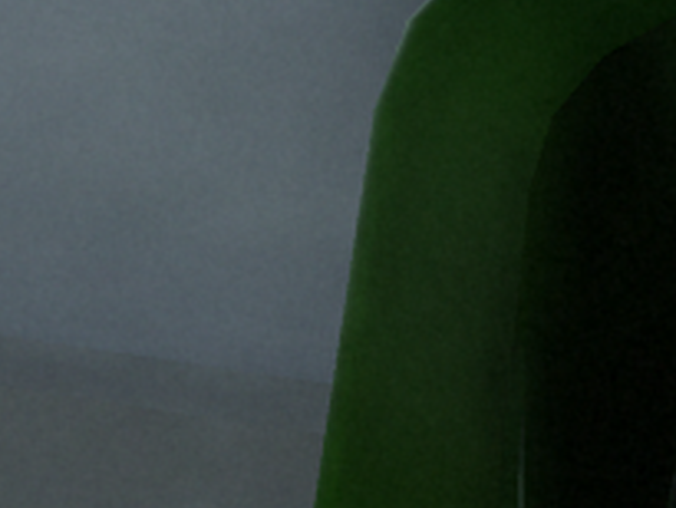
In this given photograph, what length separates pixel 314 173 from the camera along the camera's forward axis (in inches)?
10.78

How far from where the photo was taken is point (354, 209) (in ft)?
0.911

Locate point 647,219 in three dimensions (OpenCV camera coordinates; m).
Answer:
(0.028, -0.003, 0.232)

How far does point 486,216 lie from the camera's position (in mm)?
198

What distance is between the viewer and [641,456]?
256mm

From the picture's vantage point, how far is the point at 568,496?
252mm

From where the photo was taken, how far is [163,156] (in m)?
0.275

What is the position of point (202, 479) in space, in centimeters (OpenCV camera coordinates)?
(-1.6, 2.6, 29.1)

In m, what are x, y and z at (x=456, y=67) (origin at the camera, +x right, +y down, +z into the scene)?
(0.010, -0.015, 0.207)

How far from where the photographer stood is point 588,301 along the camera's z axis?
0.766 feet

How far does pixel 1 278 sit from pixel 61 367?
0.013 metres

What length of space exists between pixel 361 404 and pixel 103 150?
96mm

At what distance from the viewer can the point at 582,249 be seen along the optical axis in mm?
226

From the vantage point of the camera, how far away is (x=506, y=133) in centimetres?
20.3
